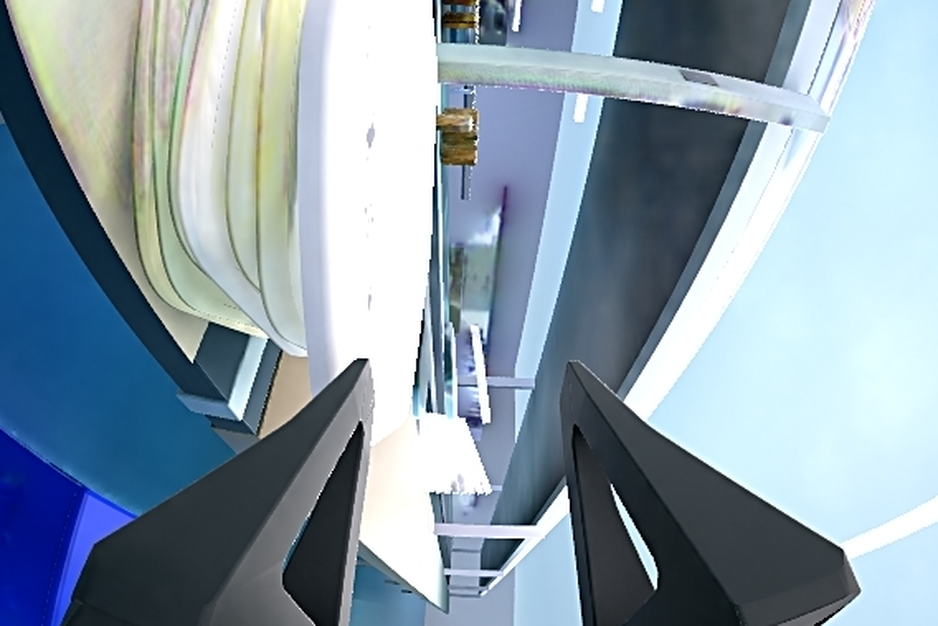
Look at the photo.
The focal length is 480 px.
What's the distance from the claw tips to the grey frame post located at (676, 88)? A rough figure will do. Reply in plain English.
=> The grey frame post located at (676, 88) lies roughly 40 cm from the fingertips.
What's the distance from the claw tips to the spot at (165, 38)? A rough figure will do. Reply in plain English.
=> The spot at (165, 38) lies roughly 15 cm from the fingertips.
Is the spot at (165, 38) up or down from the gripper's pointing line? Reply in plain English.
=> To aim directly at the spot at (165, 38), the end effector must shift, in its own frame, up.
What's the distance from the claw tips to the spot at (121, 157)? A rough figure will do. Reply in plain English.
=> The spot at (121, 157) lies roughly 14 cm from the fingertips.
